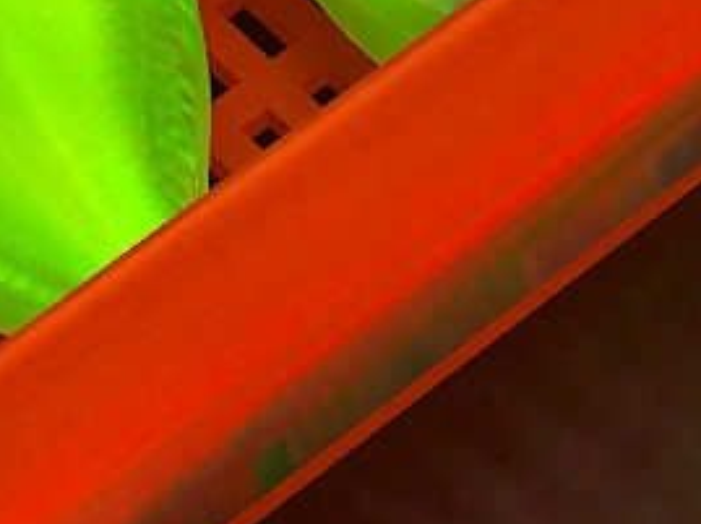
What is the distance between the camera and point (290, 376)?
Depth: 43.6 cm.

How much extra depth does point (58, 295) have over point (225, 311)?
About 7.6 cm further away.

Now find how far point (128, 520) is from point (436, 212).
I get 3.3 cm.

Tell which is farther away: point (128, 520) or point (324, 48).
Point (324, 48) is the farther one.

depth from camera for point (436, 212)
44.4 cm or so.

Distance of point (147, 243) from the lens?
Roughly 44.4 cm.

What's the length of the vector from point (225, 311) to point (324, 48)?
roughly 13.8 cm

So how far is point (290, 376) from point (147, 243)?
~1.6 cm

